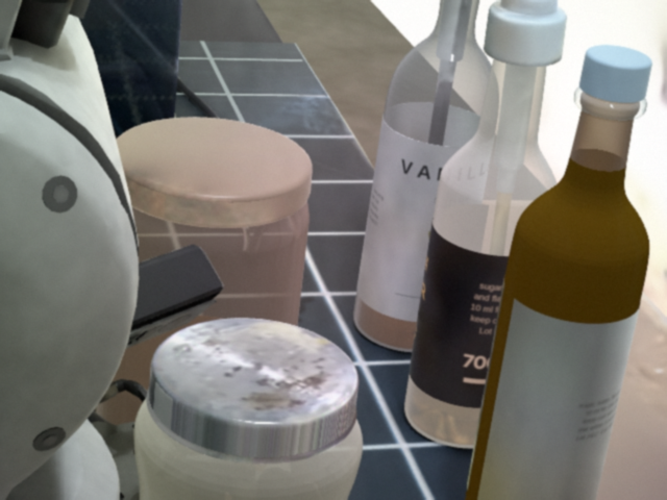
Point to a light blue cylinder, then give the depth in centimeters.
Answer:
(606,70), 74.7 centimeters

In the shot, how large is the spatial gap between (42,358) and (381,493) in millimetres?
694

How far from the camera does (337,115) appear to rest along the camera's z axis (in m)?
1.452

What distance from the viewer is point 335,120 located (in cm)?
144.0

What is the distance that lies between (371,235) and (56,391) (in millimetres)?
810

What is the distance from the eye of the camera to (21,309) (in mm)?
227

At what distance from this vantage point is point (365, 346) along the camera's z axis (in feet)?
3.494

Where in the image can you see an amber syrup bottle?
(545, 396)

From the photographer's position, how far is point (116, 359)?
24.3 centimetres

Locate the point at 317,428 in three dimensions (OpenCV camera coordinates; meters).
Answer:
(-0.006, 0.069, 0.587)

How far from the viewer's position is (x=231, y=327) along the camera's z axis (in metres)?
0.639

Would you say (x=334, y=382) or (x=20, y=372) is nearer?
(x=20, y=372)

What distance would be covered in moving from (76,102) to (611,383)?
1.984 feet

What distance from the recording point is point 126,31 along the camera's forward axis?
3.941ft

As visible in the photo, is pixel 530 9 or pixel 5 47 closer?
pixel 5 47

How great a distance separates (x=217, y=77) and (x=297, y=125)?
133mm

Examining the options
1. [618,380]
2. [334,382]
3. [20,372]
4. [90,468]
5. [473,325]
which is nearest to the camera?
[20,372]

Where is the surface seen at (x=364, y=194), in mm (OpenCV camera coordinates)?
(26, -47, 1295)

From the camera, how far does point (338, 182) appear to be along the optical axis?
4.301ft
